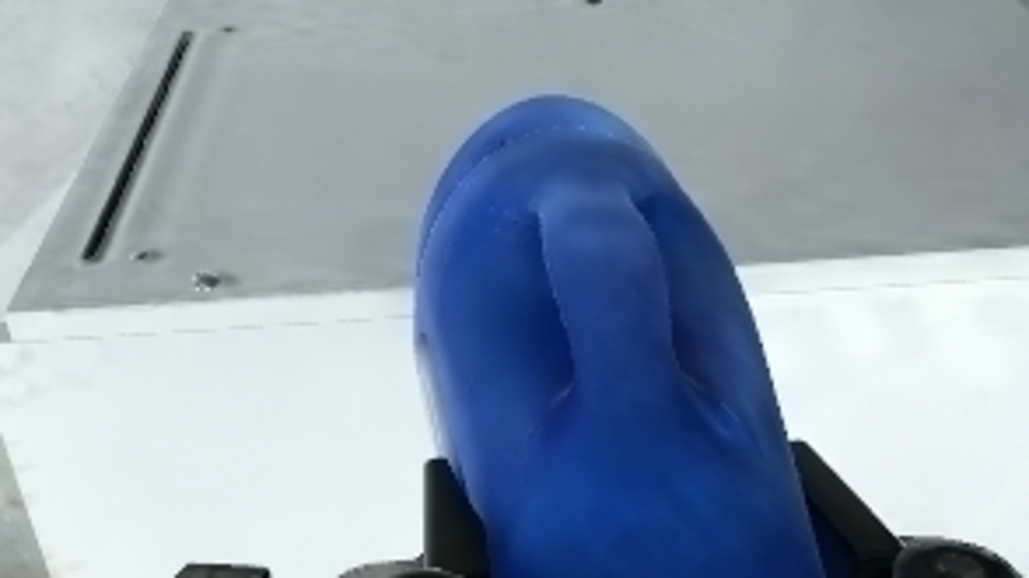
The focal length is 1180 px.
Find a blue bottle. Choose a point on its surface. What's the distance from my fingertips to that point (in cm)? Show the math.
Where the fingertips would meet: at (611, 508), depth ≈ 16.9 cm
Blue bottle: at (596, 537), depth ≈ 12.6 cm
Forward = object depth − fingertip depth = 12.6 − 16.9 = -4.3 cm
Right of the fingertips ≈ -0.9 cm
Down from the fingertips ≈ -0.6 cm
Straight-line distance = √(forward² + right² + down²) = √((-4.3)² + (-0.9)² + (-0.6)²) = 4.4 cm
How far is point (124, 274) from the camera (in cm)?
28.3
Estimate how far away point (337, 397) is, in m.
0.288
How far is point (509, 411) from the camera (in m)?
0.147
